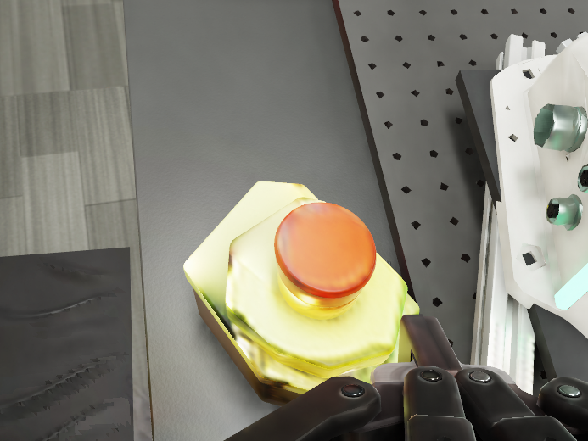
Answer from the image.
In the left-right direction, the spot at pixel x=575, y=69 is displaced from the claw by one hundred five millimetres to the right.
Measured at the fingertips, my distance to the spot at pixel x=398, y=126 is two hundred thirty millimetres.
The distance from the camera to the spot at pixel x=575, y=69 is two hundred eighty-eight millimetres.
